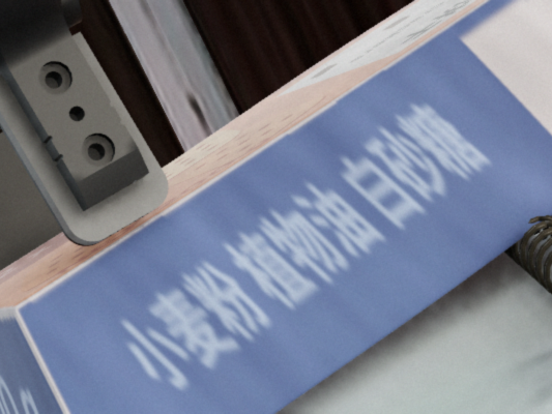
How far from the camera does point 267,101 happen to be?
0.43 m

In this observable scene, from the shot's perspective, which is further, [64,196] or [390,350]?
[390,350]

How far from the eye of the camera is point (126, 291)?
33.9cm

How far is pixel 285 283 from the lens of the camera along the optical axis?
1.141 ft

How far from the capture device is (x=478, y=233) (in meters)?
0.36

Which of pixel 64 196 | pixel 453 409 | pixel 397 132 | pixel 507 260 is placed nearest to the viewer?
pixel 453 409

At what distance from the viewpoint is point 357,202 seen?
1.162ft

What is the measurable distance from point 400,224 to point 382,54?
0.05 meters

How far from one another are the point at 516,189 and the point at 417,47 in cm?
3.7

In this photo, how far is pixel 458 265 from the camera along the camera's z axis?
359 mm

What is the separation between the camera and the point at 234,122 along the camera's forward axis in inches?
16.85

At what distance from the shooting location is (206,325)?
0.34m

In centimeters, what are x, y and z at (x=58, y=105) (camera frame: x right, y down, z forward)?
(-4.1, -1.9, 32.7)

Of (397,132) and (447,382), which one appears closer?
(447,382)

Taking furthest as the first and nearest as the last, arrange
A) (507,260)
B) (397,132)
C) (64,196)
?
(507,260) > (397,132) > (64,196)

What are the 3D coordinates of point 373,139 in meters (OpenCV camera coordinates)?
(0.020, -0.014, 0.357)

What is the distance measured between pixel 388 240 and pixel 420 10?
9.1 centimetres

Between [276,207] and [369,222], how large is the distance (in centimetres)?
2.0

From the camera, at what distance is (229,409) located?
0.34 m

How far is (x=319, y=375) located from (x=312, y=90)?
0.08 metres

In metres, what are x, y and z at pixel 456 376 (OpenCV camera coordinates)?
(0.034, 0.032, 0.326)

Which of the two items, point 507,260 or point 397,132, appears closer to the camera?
point 397,132
